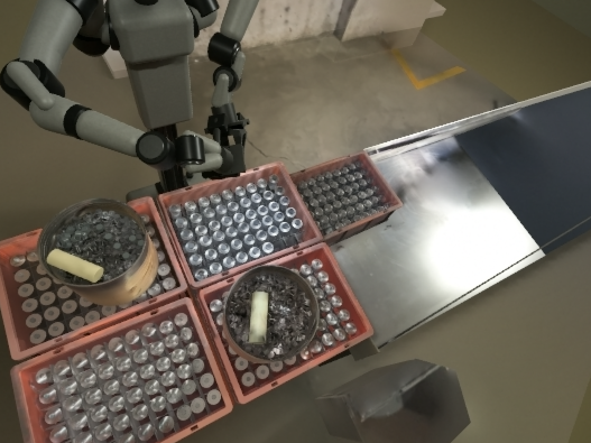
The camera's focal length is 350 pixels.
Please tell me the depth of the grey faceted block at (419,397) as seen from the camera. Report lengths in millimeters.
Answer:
1405
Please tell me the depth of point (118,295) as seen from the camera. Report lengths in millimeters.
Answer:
804
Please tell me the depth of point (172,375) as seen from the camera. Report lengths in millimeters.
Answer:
826
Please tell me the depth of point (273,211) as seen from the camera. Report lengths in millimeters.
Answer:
1083
